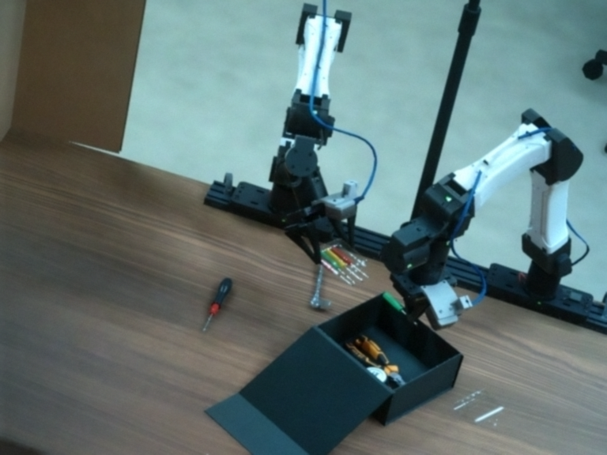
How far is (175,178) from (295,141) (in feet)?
1.435

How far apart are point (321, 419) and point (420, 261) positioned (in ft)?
1.027

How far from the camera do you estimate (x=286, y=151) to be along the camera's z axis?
369.1cm

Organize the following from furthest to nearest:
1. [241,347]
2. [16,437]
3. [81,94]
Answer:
[81,94] → [241,347] → [16,437]

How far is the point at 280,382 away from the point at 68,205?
0.590 meters

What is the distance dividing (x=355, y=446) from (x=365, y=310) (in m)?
0.293

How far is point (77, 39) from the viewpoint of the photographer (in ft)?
12.810

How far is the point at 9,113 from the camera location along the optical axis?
13.136 feet

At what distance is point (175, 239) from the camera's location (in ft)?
12.712

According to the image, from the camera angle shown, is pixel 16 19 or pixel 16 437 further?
pixel 16 19

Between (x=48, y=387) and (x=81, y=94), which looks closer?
(x=48, y=387)

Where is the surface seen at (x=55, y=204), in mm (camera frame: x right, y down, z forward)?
(-457, -42, 3889)

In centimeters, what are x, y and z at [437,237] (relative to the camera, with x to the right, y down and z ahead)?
(22.2, 1.6, 349.1)

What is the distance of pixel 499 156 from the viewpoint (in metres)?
3.520

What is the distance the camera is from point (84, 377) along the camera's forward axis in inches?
139.56

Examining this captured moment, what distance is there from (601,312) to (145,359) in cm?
88.2

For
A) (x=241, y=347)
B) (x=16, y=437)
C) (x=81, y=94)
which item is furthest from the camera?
(x=81, y=94)

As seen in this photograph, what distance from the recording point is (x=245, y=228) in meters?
3.938

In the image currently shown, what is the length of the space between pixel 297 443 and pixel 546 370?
531 mm

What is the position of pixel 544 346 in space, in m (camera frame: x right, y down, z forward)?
(0.439, 0.216, 3.832)

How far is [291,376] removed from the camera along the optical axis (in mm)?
3582

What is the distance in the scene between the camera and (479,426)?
363.2 cm

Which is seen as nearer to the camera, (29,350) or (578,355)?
(29,350)
